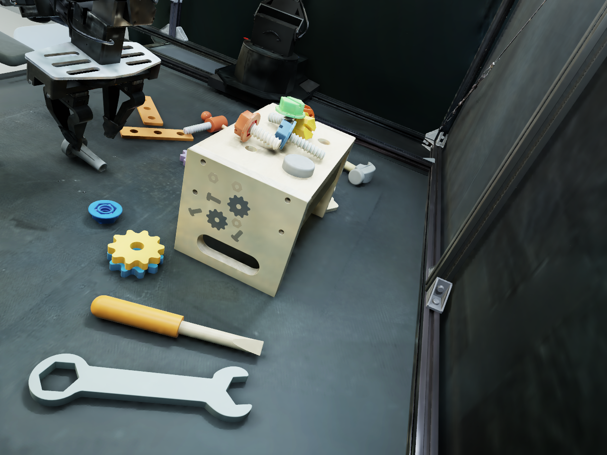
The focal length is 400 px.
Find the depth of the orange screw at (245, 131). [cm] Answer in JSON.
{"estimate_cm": 40.2}
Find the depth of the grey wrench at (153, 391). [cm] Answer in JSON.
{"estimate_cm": 30.6}
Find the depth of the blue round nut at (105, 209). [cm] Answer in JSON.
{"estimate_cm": 45.7}
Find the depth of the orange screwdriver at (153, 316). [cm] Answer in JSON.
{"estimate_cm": 34.7}
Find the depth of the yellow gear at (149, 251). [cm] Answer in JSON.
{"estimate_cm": 40.9}
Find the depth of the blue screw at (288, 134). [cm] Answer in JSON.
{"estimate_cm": 41.1}
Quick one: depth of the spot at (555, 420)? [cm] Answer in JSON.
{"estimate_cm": 22.0}
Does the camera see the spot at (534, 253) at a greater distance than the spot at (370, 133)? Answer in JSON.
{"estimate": false}
